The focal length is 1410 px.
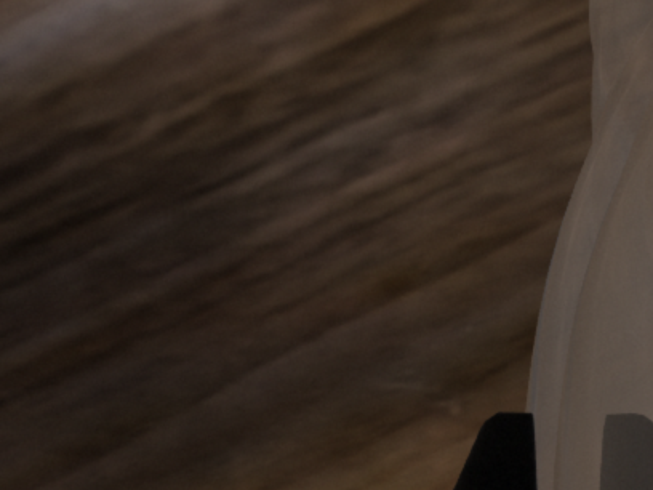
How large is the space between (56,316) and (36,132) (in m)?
0.029

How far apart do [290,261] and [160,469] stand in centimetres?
4.5

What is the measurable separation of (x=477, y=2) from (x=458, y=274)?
0.041 m

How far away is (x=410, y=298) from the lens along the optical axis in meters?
0.191

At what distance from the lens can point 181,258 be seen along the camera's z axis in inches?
7.39

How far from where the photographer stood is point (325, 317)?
0.194 m

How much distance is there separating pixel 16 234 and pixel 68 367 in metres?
0.023

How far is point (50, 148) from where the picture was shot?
178mm

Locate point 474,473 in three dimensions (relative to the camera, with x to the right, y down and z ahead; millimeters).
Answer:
(9, 14, 87)

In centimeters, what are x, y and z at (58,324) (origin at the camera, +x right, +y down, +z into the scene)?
(-3.6, 1.1, 19.5)

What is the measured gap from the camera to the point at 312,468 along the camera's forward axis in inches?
8.35

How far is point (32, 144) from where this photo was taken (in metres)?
0.177

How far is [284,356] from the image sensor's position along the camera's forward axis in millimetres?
198

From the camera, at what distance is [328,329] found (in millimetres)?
195

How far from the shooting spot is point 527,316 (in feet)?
0.632

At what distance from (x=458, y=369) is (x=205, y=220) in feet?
0.139

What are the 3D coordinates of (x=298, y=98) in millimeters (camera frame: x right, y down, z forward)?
(-3, -18, 172)

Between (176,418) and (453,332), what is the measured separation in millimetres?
43
